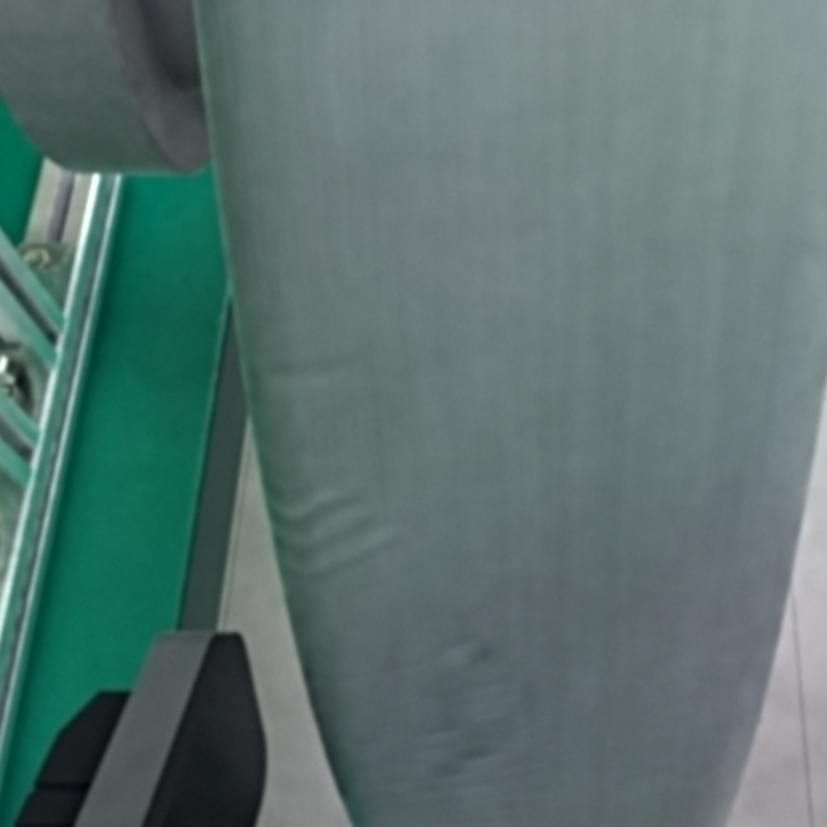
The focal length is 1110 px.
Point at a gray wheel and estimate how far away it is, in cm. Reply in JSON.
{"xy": [584, 630], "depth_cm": 7.4}
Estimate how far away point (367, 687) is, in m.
0.079
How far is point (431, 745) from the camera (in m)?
0.083
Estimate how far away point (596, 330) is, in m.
0.061
